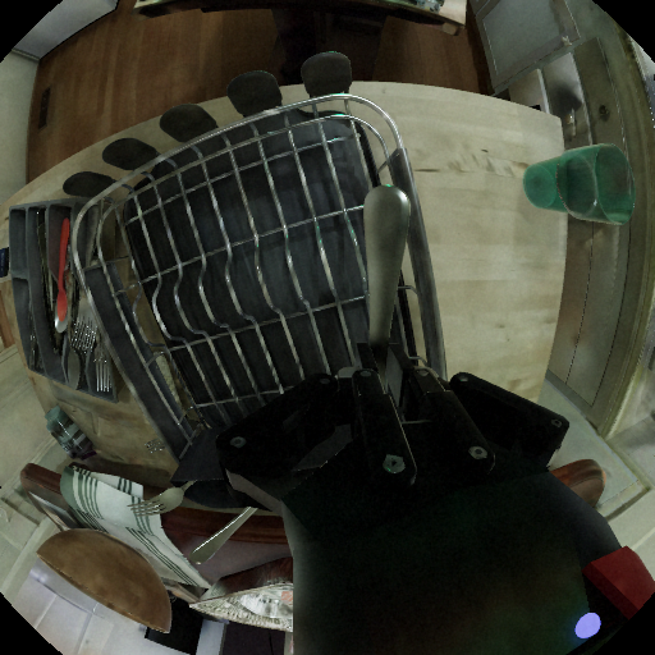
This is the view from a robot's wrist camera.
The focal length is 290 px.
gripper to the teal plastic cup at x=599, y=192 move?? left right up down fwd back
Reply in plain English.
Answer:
About 11.9 in right, 6.2 in up and 3.9 in forward.
